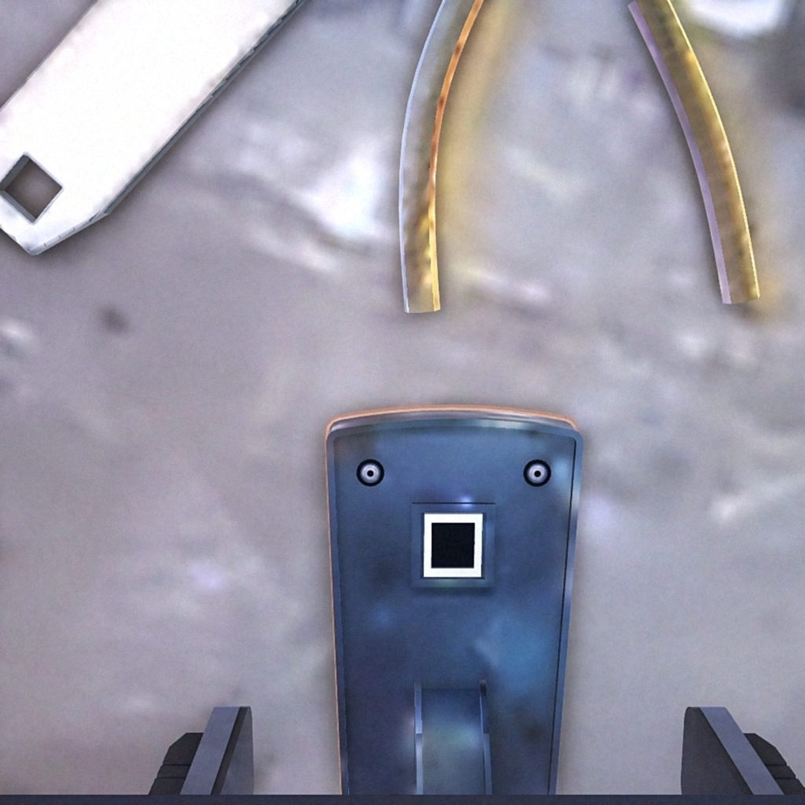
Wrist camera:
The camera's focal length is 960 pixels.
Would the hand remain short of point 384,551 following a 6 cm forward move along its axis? No
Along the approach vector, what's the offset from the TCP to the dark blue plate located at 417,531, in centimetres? 3.0 cm
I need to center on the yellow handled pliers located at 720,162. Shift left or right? Right
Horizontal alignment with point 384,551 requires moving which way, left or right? Left
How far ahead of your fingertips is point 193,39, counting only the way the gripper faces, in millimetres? 33 mm
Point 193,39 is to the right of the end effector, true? No
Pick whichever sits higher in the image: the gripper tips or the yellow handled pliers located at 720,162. The yellow handled pliers located at 720,162
